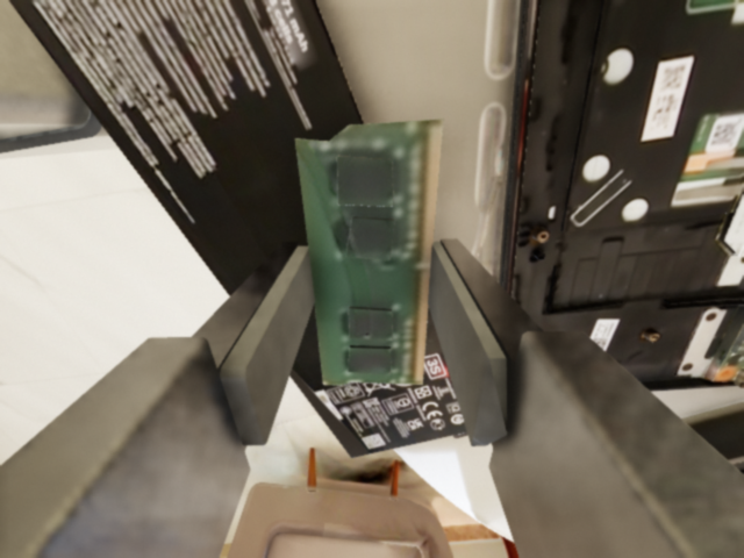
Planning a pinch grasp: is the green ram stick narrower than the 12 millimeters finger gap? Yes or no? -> no
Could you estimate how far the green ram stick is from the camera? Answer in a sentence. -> I'd say 70 millimeters.
